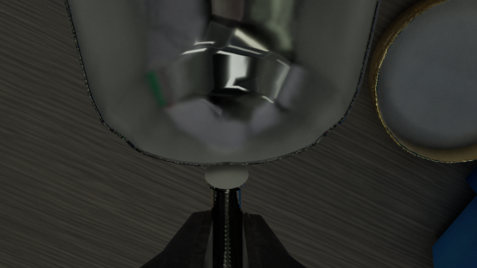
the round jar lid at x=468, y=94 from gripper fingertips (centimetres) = 15.9
